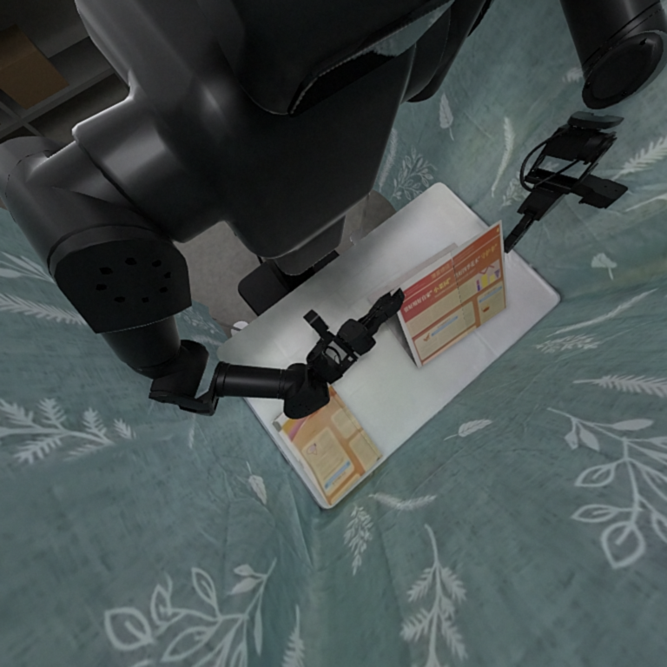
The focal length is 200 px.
Operator: Please tell me the depth of the flat orange printed rectangle at pixel x=327, y=438 as seen from the camera. (in centimetres) Digits only.
Robot: 56.4
Operator: Please tell me the depth of the folded orange printed paper at pixel x=464, y=276 as seen from the camera. (in centimetres) Digits only.
Robot: 54.0
Operator: Please tell me the depth of the surface at x=99, y=232 as seen from the camera. (in centimetres) Digits only.
Robot: 14.2
Operator: Please tell me the depth of the surface at x=434, y=48 as seen from the camera. (in centimetres) Digits only.
Robot: 22.1
Operator: Please tell me the depth of the surface at x=320, y=148 as seen from the camera. (in centimetres) Digits only.
Robot: 20.2
Operator: Please tell me the depth of the surface at x=149, y=313 as seen from the camera. (in centimetres) Digits only.
Robot: 20.7
